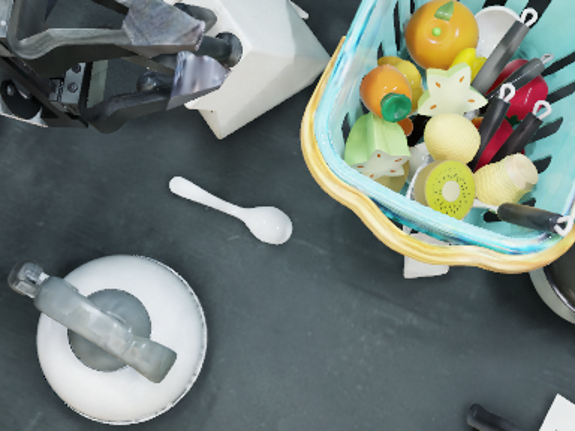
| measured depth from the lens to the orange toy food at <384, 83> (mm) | 585 |
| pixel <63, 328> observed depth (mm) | 558 |
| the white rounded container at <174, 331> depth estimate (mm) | 568 |
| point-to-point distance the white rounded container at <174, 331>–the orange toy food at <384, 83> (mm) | 229 |
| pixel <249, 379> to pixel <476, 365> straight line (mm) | 175 |
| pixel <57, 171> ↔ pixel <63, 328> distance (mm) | 150 |
